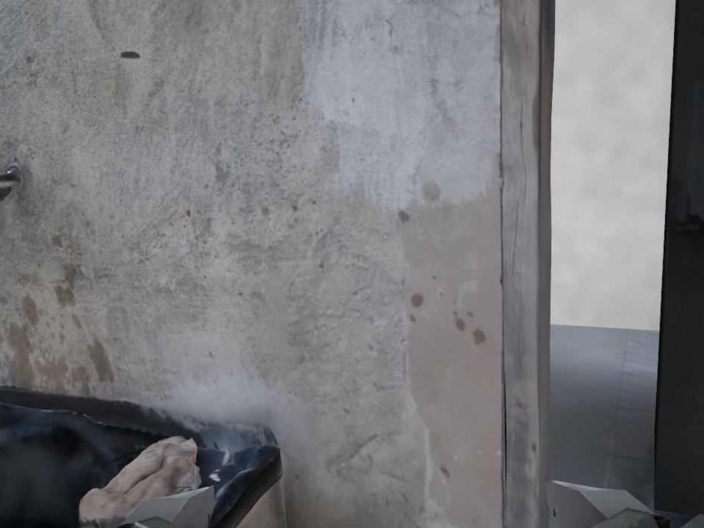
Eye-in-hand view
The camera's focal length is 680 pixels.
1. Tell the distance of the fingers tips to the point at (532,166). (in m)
0.421
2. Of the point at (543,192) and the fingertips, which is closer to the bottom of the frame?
the fingertips
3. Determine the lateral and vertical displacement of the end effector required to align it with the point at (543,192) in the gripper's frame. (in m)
0.166 right, 0.148 up
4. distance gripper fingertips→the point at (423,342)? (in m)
0.448
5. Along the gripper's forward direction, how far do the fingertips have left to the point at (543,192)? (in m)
0.384
